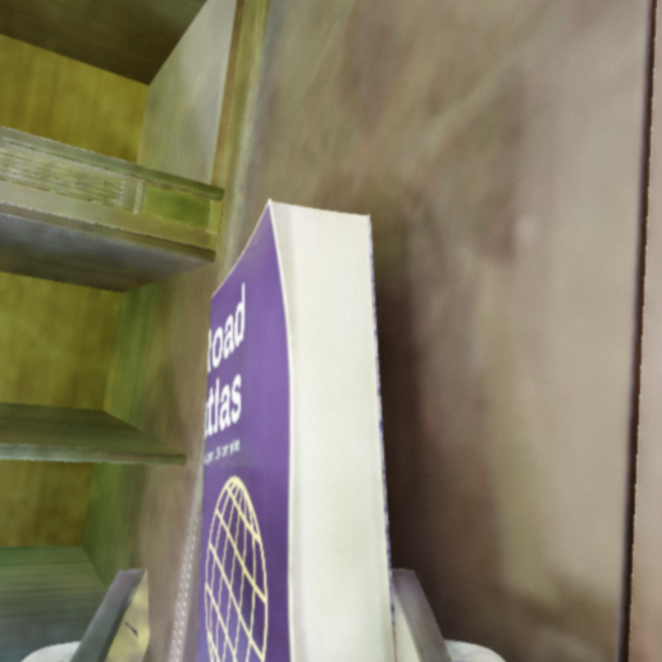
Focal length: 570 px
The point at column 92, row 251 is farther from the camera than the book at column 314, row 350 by 18 centimeters.
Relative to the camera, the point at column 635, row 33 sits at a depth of 13 centimeters.
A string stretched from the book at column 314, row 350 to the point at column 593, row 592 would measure 8 centimeters.
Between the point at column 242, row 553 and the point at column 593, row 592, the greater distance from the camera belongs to the point at column 242, row 553.
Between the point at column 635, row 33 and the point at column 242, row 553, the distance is 16 centimeters.
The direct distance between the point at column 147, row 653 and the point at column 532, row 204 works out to 32 centimeters.
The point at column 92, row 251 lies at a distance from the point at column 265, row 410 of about 23 centimeters.
